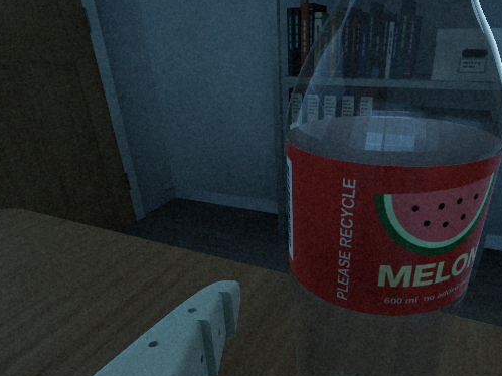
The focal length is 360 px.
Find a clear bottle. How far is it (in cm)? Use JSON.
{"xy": [432, 73], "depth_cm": 7.8}
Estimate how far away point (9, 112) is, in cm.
142.0
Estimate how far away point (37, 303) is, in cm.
30.8
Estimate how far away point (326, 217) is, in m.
0.098
